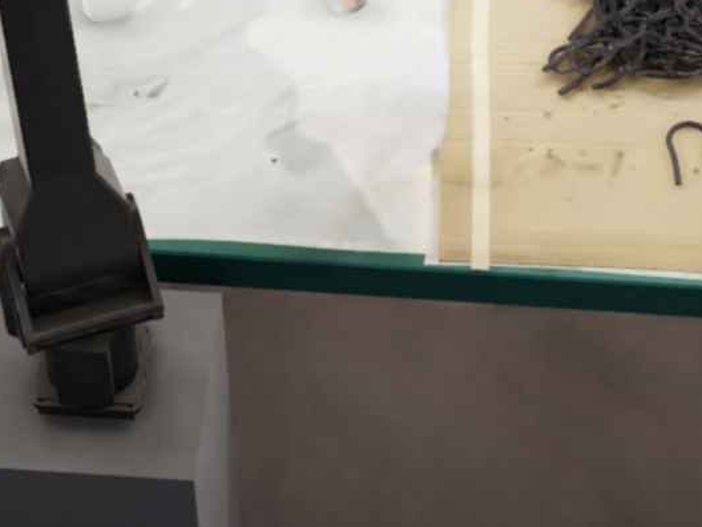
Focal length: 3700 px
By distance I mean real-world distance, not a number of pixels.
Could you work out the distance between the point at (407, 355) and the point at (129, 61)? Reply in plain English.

The point at (407, 355) and the point at (129, 61) are 0.83 m apart.

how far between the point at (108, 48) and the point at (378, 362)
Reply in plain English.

Taking depth into account, the point at (108, 48) and the point at (378, 362) are 0.82 m apart.

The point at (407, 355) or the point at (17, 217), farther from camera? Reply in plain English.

Comparing the point at (407, 355) with the point at (17, 217), the object at greater depth is the point at (407, 355).

